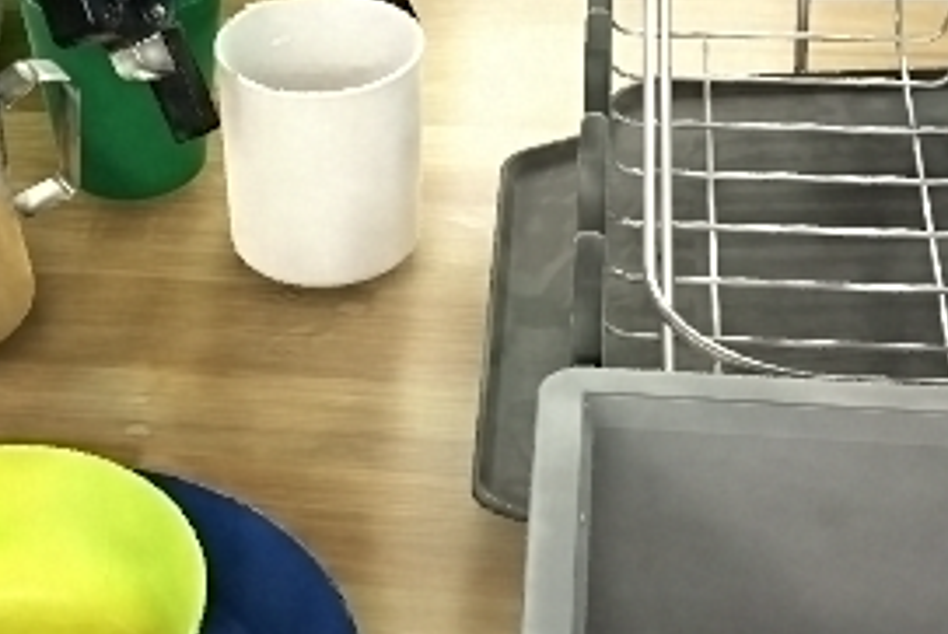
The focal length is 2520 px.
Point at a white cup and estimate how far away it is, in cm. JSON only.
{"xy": [337, 201], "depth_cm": 85.8}
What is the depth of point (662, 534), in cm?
64.2
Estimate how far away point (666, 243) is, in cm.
74.9
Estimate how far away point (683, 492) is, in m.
0.634
